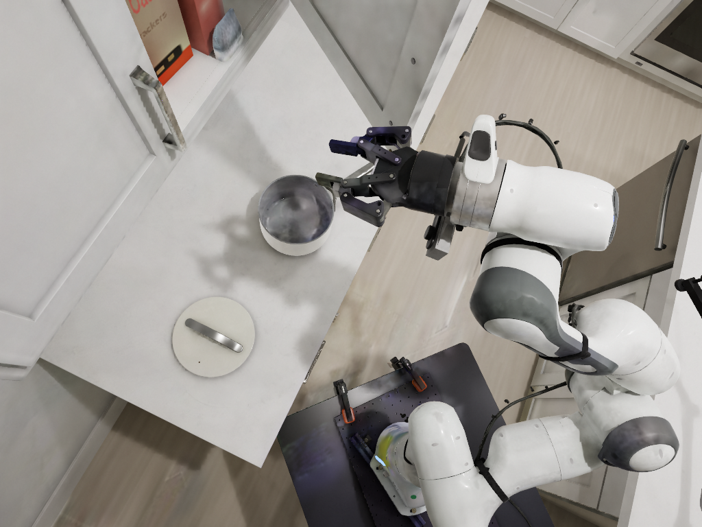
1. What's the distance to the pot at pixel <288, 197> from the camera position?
Around 1.26 m
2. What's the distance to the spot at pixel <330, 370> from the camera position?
Around 2.06 m
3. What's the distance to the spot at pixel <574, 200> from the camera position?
Around 0.46 m
